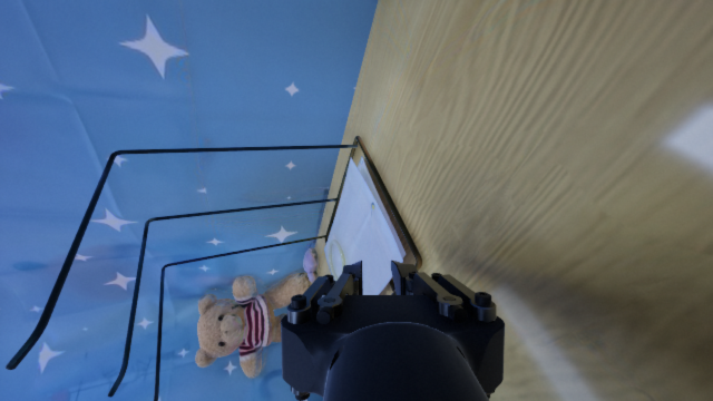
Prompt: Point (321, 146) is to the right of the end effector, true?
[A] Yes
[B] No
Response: B

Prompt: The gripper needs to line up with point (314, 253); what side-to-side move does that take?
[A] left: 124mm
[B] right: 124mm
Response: A

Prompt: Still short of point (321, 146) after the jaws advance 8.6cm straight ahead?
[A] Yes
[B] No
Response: A

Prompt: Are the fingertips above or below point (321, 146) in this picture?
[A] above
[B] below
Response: B

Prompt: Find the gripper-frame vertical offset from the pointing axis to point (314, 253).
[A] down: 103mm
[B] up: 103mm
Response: A

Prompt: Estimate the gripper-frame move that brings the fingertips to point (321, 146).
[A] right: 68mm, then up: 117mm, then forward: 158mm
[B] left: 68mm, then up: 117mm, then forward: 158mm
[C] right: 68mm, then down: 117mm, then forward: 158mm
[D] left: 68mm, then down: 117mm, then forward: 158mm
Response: B

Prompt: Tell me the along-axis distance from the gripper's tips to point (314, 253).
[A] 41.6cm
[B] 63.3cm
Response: A

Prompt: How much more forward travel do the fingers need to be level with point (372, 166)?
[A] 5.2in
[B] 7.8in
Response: A

